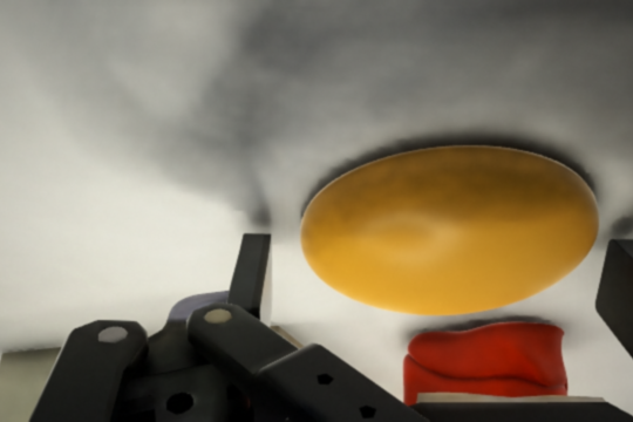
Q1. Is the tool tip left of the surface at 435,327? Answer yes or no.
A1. yes

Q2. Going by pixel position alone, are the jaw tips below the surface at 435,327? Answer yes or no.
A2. no

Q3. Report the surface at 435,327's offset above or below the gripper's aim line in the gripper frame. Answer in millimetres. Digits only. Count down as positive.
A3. 52

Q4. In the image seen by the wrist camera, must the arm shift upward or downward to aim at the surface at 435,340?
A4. down

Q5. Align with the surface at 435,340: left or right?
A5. right

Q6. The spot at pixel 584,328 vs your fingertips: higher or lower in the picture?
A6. lower

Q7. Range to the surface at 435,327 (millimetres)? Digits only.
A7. 223

